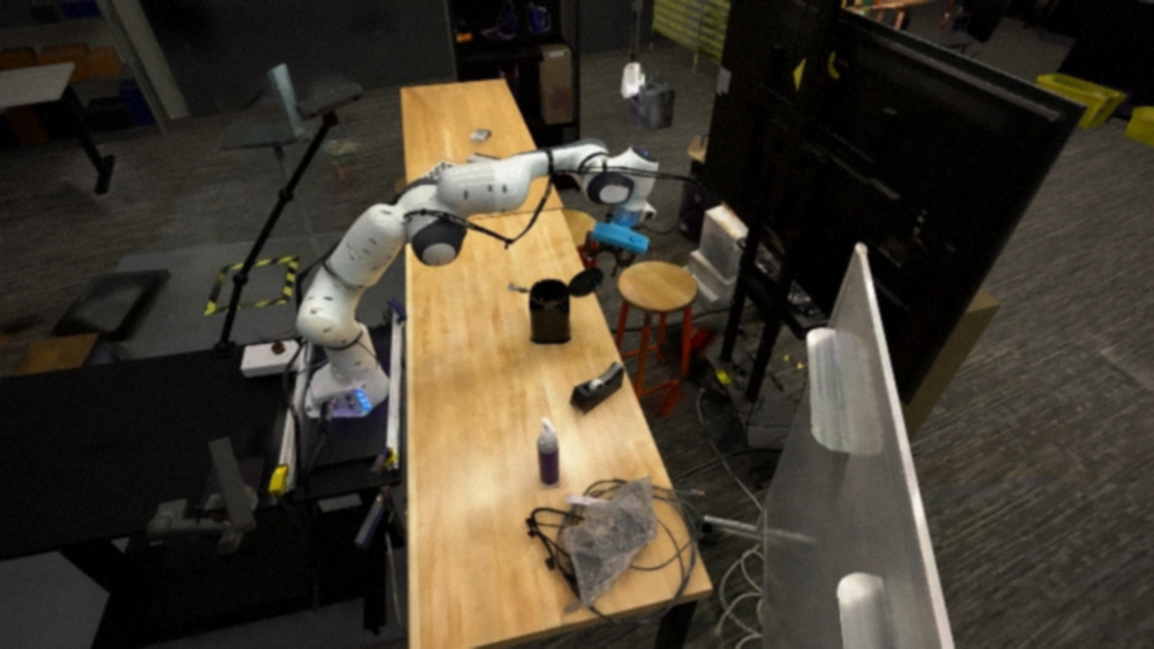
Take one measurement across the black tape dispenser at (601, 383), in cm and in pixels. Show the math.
Actual size ≈ 16.7 cm
Endpoints: (572, 406), (623, 368)
Size in the image = √((623 - 572)² + (406 - 368)²) = 64 px
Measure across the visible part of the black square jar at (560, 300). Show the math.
Actual size ≈ 18.2 cm
Endpoints: (557, 279), (567, 341)
Size in the image = √((567 - 557)² + (341 - 279)²) = 63 px
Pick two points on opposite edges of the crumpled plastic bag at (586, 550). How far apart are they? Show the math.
Actual size ≈ 23.5 cm
Endpoints: (546, 563), (657, 529)
Size in the image = √((657 - 546)² + (563 - 529)²) = 116 px
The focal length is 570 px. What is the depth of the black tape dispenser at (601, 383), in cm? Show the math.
Depth = focal length × actual size / size in the image = 570 × 16.7 / 64 = 148.7 cm
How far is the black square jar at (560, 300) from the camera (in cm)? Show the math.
Depth = focal length × actual size / size in the image = 570 × 18.2 / 63 = 164.7 cm
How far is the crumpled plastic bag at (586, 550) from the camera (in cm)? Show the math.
Depth = focal length × actual size / size in the image = 570 × 23.5 / 116 = 115.5 cm
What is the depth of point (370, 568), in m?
2.006
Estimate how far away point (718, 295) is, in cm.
314.4
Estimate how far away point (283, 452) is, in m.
1.415
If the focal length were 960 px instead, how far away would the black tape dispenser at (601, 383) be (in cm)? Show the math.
Depth = focal length × actual size / size in the image = 960 × 16.7 / 64 = 250.5 cm
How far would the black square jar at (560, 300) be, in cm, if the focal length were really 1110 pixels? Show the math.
Depth = focal length × actual size / size in the image = 1110 × 18.2 / 63 = 320.7 cm
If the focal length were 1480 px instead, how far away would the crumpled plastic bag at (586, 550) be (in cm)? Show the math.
Depth = focal length × actual size / size in the image = 1480 × 23.5 / 116 = 299.8 cm
